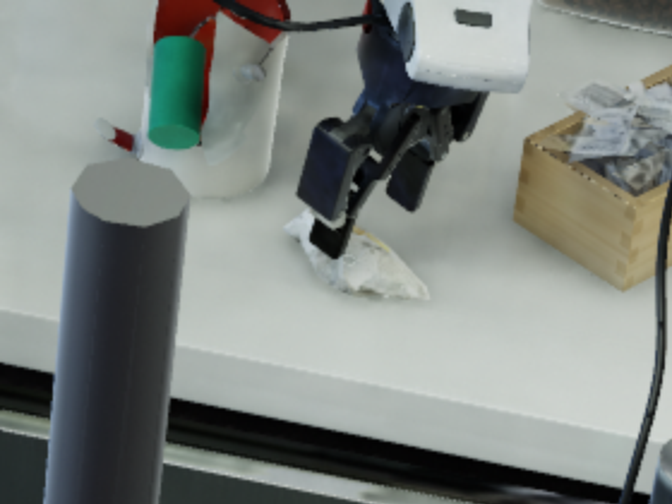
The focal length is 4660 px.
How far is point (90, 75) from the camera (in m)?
2.821
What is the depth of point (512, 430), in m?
2.619
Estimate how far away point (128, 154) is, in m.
2.760
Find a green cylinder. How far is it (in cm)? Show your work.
Pixel: (166, 109)
Opposite edges: (172, 148), (180, 36)
Span in the image = √((180 − 172)² + (148 − 36)²) = 112 px
Real span ≈ 6.6 cm
Distance = focal length × real span / span in the image = 4660 × 6.6 / 112 = 274.6 cm
